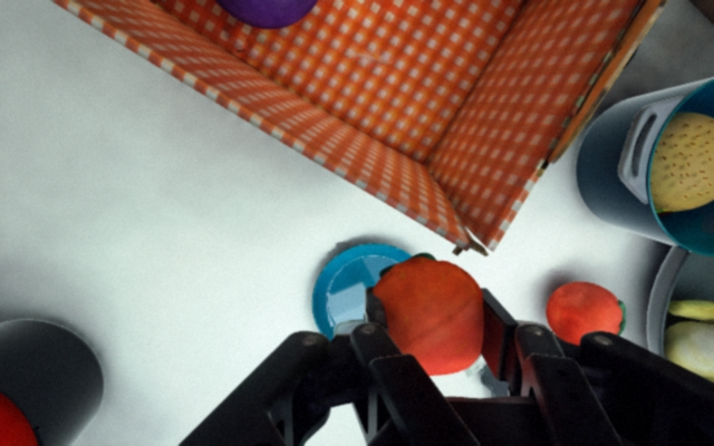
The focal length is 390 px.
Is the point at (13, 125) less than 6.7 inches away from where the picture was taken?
no
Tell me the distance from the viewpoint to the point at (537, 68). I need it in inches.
about 8.0 inches
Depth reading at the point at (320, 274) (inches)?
about 11.9 inches
